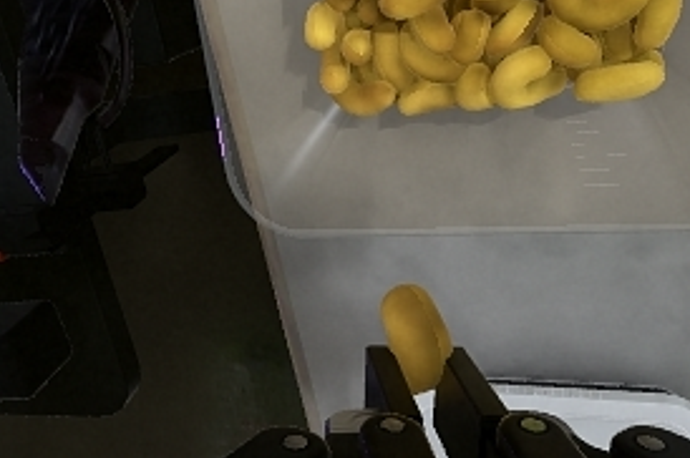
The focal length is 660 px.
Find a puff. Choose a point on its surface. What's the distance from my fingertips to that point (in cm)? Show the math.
Where the fingertips would meet: pixel (414, 384), depth ≈ 16.7 cm
Puff: pixel (421, 335), depth ≈ 15.4 cm
Forward = object depth − fingertip depth = 15.4 − 16.7 = -1.3 cm
Right of the fingertips ≈ -0.1 cm
Down from the fingertips ≈ -1.4 cm
Total distance = √(forward² + right² + down²) = √((-1.3)² + (-0.1)² + (-1.4)²) = 1.9 cm
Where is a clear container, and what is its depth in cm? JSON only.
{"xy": [467, 182], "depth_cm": 22.4}
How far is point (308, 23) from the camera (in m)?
0.282
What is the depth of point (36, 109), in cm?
38.1
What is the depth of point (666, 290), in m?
0.338
